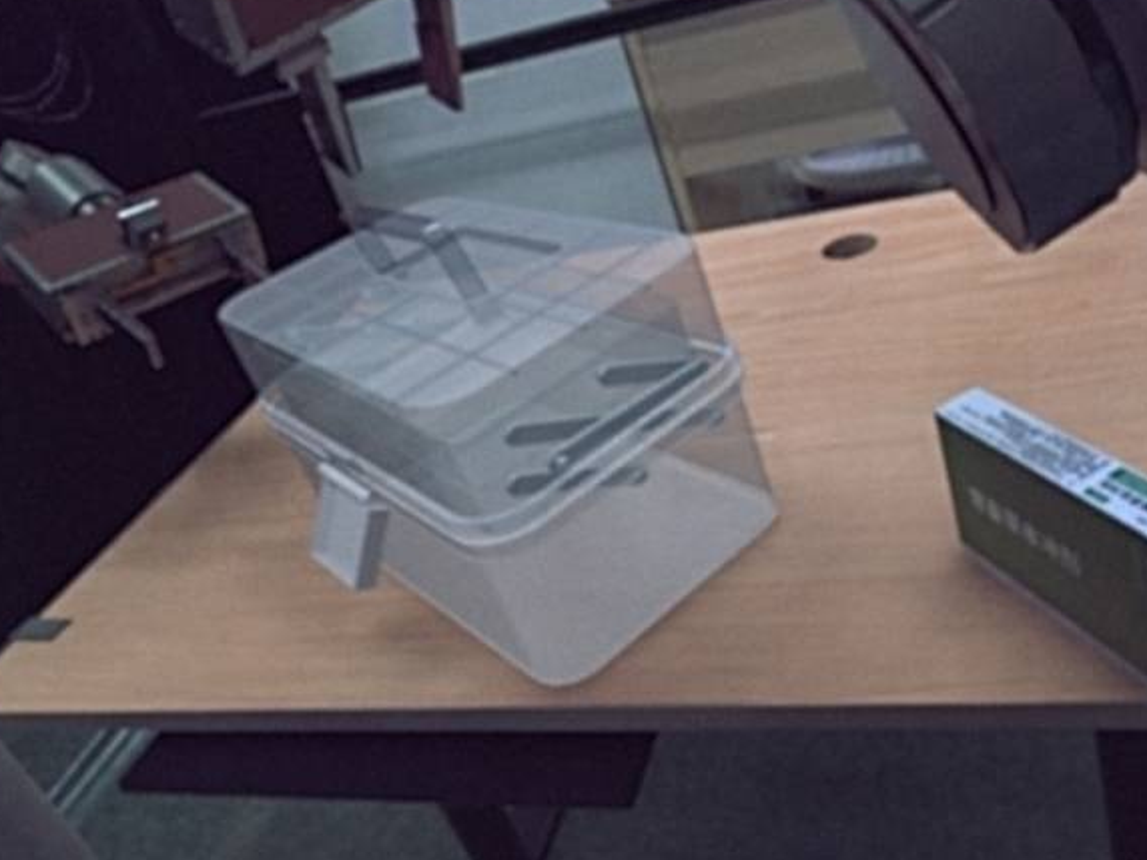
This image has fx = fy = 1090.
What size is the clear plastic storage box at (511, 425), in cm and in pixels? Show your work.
Physical span ≈ 26.1 cm
Edges: (319, 498), (733, 342)
Apparent span = √((733 − 319)² + (498 − 342)²) = 442 px
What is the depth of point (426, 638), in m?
0.640
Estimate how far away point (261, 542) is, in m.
0.793
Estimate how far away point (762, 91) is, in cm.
192.7
